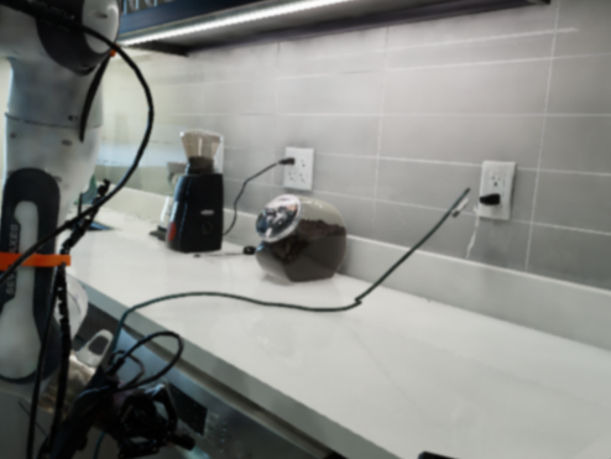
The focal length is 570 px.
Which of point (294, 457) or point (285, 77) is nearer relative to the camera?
point (294, 457)

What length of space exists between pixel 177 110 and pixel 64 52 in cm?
157.7

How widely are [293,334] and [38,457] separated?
43.9cm

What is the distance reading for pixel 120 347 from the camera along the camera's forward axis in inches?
43.90

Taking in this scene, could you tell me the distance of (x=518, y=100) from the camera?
1133 mm

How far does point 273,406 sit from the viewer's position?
2.553 ft

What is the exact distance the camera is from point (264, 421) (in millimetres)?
785

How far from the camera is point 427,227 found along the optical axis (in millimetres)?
1308

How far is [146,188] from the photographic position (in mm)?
2311

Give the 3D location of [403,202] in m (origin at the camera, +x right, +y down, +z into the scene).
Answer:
(0.231, -0.064, 1.354)

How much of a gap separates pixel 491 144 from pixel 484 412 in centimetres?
62.1

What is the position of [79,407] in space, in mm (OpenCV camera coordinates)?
(-280, 221, 704)

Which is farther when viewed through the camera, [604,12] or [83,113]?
[604,12]

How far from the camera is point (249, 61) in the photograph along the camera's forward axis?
176.4 centimetres

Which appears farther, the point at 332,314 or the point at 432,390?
the point at 332,314

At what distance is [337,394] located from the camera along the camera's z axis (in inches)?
30.22

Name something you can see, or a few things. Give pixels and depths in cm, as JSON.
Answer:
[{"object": "black coffee grinder", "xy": [200, 222], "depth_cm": 165.4}]

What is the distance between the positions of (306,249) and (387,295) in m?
0.218
